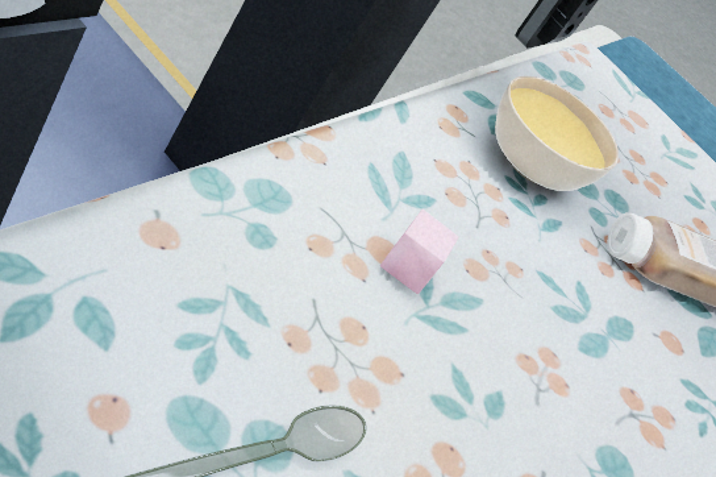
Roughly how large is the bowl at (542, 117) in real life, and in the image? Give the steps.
Actual size ≈ 11.0 cm
Edge pixels: (504, 91), (595, 181)
Apparent size = √((595 - 504)² + (181 - 91)²) = 128 px
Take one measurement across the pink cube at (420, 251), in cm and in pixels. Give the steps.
Actual size ≈ 4.9 cm
Edge pixels: (399, 280), (441, 224)
Apparent size = √((441 - 399)² + (280 - 224)²) = 70 px
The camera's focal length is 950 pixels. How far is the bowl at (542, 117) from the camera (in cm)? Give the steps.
Distance = focal length · actual size / apparent size = 950 · 11.0 / 128 = 81.6 cm
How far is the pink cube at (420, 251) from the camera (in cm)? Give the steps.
Distance = focal length · actual size / apparent size = 950 · 4.9 / 70 = 66.5 cm
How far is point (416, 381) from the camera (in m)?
0.596
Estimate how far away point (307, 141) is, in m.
0.716
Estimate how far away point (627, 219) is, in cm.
82.9
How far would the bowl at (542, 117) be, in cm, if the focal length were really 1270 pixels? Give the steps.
Distance = focal length · actual size / apparent size = 1270 · 11.0 / 128 = 109.1 cm
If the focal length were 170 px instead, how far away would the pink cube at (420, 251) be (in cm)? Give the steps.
Distance = focal length · actual size / apparent size = 170 · 4.9 / 70 = 11.9 cm
